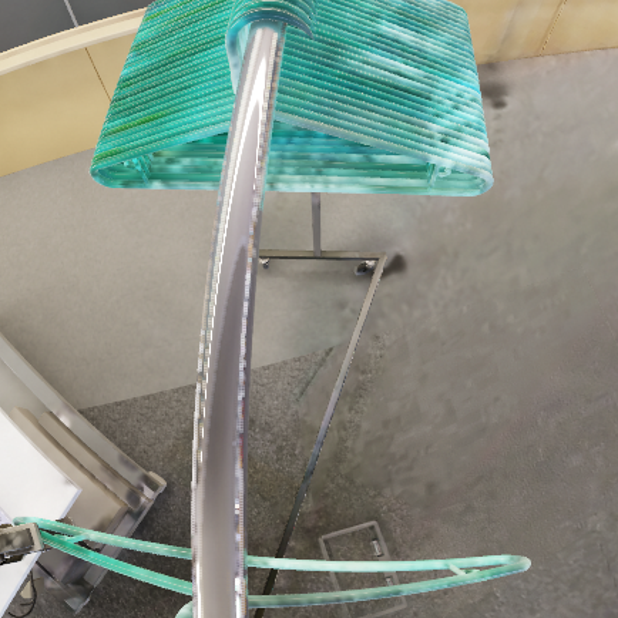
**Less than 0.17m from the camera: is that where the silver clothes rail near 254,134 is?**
No.

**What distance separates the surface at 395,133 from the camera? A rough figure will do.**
About 0.4m.

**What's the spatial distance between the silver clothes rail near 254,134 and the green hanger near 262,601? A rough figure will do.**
Approximately 0.3m.

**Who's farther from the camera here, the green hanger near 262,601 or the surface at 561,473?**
The surface at 561,473 is more distant.

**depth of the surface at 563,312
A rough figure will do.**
Estimated at 1.9m.

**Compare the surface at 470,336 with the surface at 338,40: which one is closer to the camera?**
That would be the surface at 338,40.

